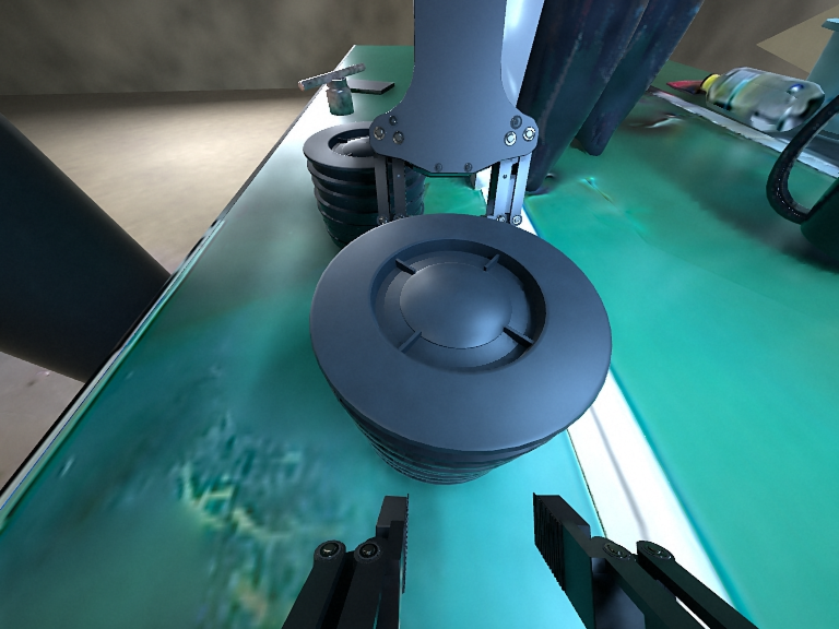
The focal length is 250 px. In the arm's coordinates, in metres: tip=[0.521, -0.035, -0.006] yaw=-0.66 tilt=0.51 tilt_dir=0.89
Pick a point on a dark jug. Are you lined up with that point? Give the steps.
Dark jug: pixel (825, 221)
Spot straight below the gripper: (451, 513)
Gap right in the image ≈ 0.381 m
Gap up in the image ≈ 0.226 m
Image right, in the arm's axes = (cos(yaw), sin(yaw)) = (cos(-0.66), sin(-0.66)) = (0.790, -0.613)
Image up, in the arm's axes = (-sin(yaw), cos(yaw)) = (0.613, 0.790)
Move = gap right * image right + gap up * image up = 0.381 * (0.790, -0.613) + 0.226 * (0.613, 0.790) = (0.440, -0.055) m
New position = tip + move = (0.521, -0.035) + (0.440, -0.055) = (0.961, -0.090) m
Distance to move = sqrt(0.440^2 + (-0.055)^2) = 0.443 m
Lined up (within 0.02 m)? 0.443 >= 0.02, so no
